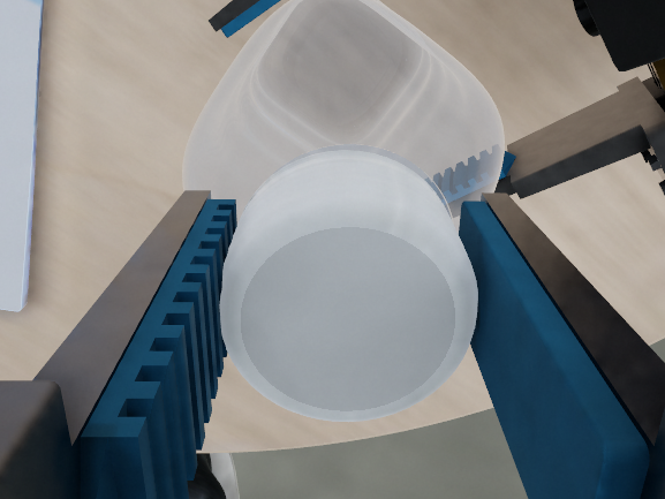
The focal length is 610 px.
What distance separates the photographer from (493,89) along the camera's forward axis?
0.282 m

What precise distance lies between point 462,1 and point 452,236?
0.744 feet

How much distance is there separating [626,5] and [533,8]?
0.177 m

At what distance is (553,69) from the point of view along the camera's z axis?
279mm

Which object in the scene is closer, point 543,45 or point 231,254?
point 231,254

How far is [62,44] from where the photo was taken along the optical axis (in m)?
0.274

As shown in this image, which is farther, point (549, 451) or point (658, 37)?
point (658, 37)

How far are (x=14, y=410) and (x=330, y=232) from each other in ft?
0.129

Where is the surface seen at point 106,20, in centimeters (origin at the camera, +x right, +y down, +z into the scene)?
(-10.1, -10.2, 26.9)

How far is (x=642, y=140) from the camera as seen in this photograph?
153 mm

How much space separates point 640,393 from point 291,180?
47 mm

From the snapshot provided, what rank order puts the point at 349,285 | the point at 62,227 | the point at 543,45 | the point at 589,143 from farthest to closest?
the point at 62,227 → the point at 543,45 → the point at 589,143 → the point at 349,285

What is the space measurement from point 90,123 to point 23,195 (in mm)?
50

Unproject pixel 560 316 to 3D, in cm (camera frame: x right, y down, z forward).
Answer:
(2.1, 0.6, 5.6)

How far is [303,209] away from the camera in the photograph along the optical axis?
0.225 ft

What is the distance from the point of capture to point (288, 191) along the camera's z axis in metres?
0.074

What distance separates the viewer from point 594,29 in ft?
0.389

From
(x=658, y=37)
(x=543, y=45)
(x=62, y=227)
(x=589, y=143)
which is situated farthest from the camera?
(x=62, y=227)

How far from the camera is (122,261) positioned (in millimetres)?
320

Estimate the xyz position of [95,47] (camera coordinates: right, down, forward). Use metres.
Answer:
(-0.108, -0.092, 0.274)

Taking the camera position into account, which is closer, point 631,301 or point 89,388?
point 89,388

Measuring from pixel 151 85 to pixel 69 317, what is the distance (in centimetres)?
13.8

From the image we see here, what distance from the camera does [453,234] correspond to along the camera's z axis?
73 mm
